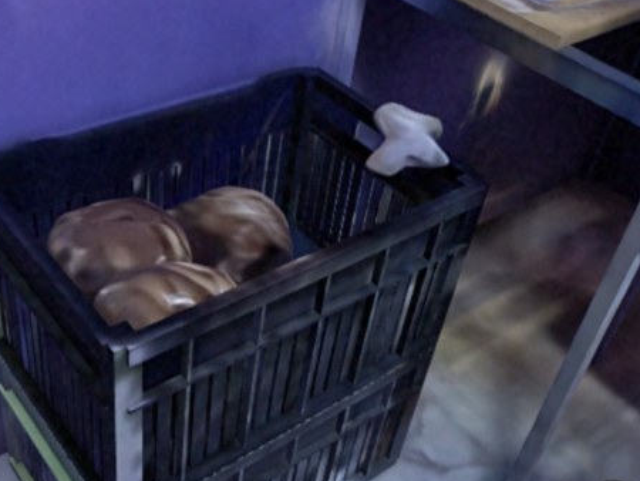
Input: How far from point 263,394 is the black plastic crate @ 275,345?
a. 6.9 in b. 3.3 in c. 1.6 in d. 0.8 in
Output: b
Input: Looking at this photo, what's the depth of point 457,246?
a. 43.3 in b. 29.0 in c. 64.8 in
Output: a
Input: Check whether the distance from the camera to point 431,320 is below 20 in.
a. Yes b. No
Output: b
Input: Tell me the distance from the viewpoint to the black plastic crate @ 275,345.
a. 23.9 in b. 37.7 in c. 59.3 in d. 15.2 in
Output: b
Input: I need the actual distance from point 357,417 to point 431,320, not the on-screen one.
a. 7.2 in b. 3.8 in
Output: a
